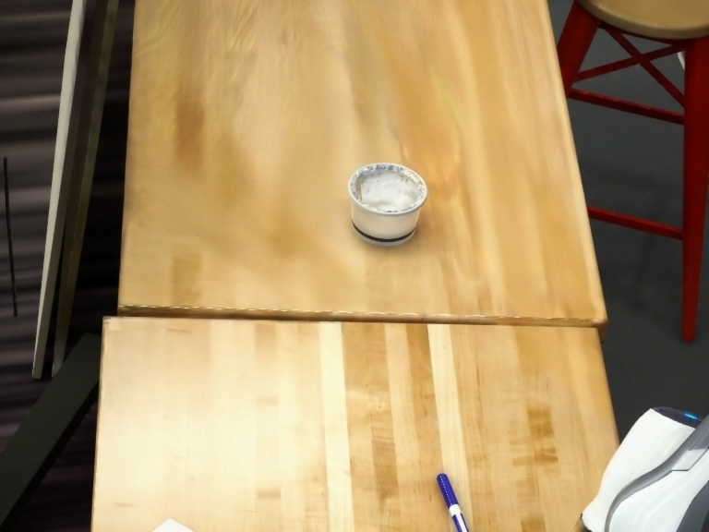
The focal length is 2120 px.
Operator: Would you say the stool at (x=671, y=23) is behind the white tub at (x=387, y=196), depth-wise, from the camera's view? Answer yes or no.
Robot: yes
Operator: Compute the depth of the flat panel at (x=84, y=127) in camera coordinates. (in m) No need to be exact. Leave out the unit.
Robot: 3.7
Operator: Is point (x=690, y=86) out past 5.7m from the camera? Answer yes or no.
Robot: no
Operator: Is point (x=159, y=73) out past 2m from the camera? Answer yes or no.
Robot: yes
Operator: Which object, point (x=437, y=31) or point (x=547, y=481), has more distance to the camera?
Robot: point (x=437, y=31)
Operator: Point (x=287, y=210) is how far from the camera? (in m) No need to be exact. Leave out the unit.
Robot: 2.7
